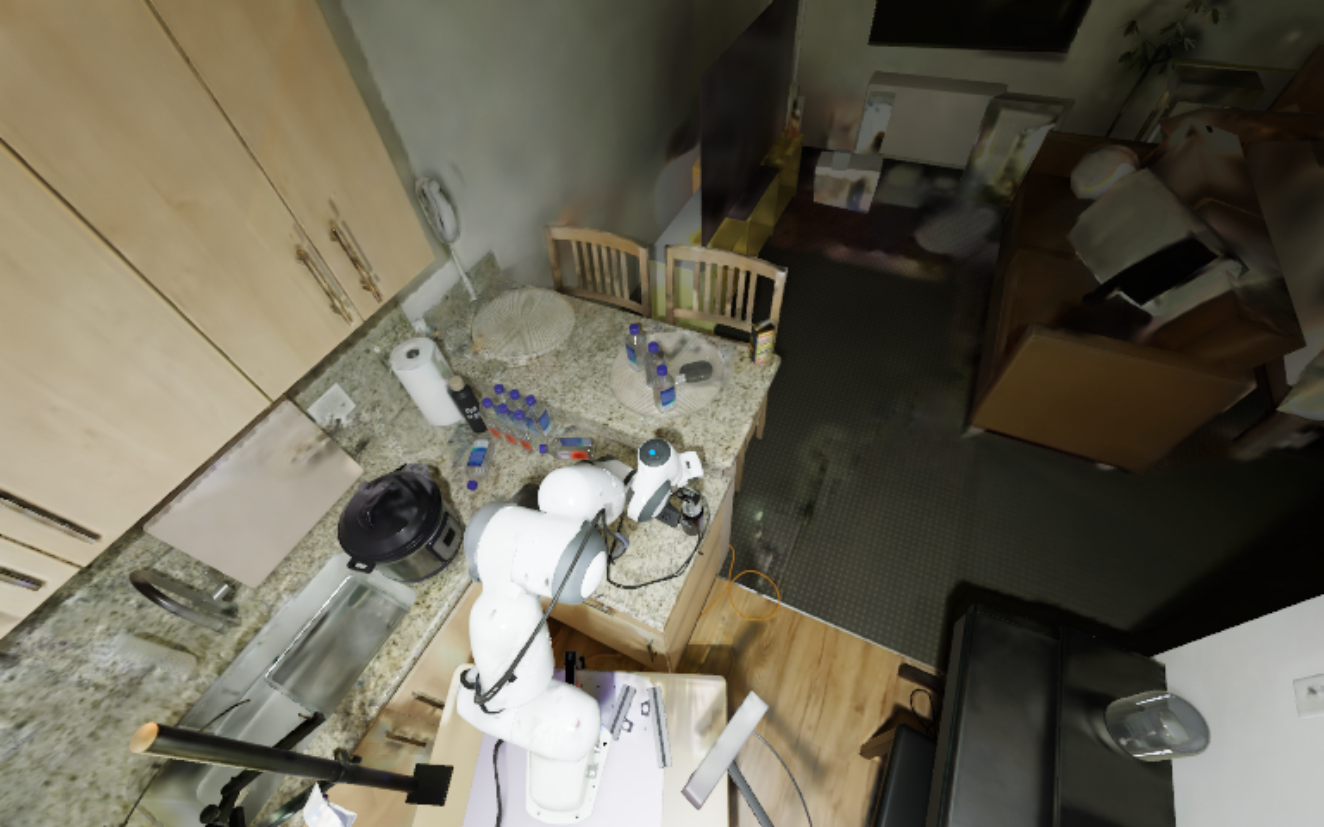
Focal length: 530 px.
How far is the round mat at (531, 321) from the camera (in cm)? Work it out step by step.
Actual span: about 36.7 cm
Edges: (474, 321), (570, 321)
Span in pixels = 570 - 474 = 96 px
Distance = focal length * actual span / span in pixels = 530 * 36.7 / 96 = 202.6 cm
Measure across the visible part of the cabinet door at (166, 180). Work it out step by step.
Actual span: about 27.0 cm
Edges: (95, 229), (236, 133)
Span in pixels = sqrt((236 - 95)^2 + (229 - 133)^2) = 171 px
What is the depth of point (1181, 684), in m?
1.241
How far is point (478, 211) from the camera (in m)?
1.952
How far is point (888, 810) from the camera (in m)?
1.382
